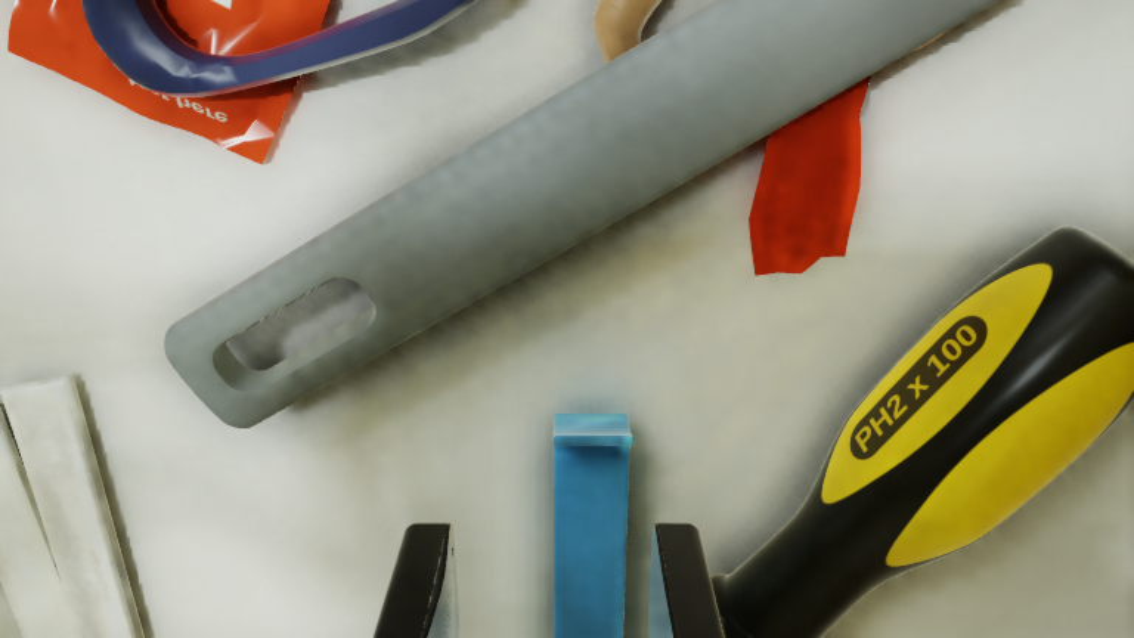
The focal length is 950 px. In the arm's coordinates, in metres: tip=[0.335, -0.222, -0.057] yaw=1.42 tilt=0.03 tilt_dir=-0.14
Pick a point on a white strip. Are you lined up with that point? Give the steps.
White strip: at (78, 491)
Spot straight below the gripper: (553, 497)
Offset right in the image ~ -0.086 m
Offset up in the image ~ -0.001 m
Image right, in the arm's axes = (cos(yaw), sin(yaw)) = (cos(1.42), sin(1.42)) = (0.150, 0.989)
Image up, in the arm's axes = (-sin(yaw), cos(yaw)) = (-0.989, 0.150)
Move = offset right * image right + offset up * image up = -0.086 * (0.150, 0.989) + (-0.001) * (-0.989, 0.150) = (-0.012, -0.085) m
Target = tip + move = (0.335, -0.222) + (-0.012, -0.085) = (0.323, -0.307) m
Distance to move = sqrt((-0.012)**2 + (-0.085)**2) = 0.086 m
Lined up (within 0.02 m)? 0.086 >= 0.02, so no
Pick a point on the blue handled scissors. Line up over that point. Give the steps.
Blue handled scissors: at (203, 74)
Spot straight below the gripper: (553, 497)
Offset right in the image ~ -0.050 m
Offset up in the image ~ 0.073 m
Image right, in the arm's axes = (cos(yaw), sin(yaw)) = (cos(1.42), sin(1.42)) = (0.150, 0.989)
Image up, in the arm's axes = (-sin(yaw), cos(yaw)) = (-0.989, 0.150)
Move = offset right * image right + offset up * image up = -0.050 * (0.150, 0.989) + 0.073 * (-0.989, 0.150) = (-0.080, -0.038) m
Target = tip + move = (0.335, -0.222) + (-0.080, -0.038) = (0.255, -0.260) m
Distance to move = sqrt((-0.080)**2 + (-0.038)**2) = 0.089 m
Lined up before moving (within 0.02 m)? 0.089 >= 0.02, so no
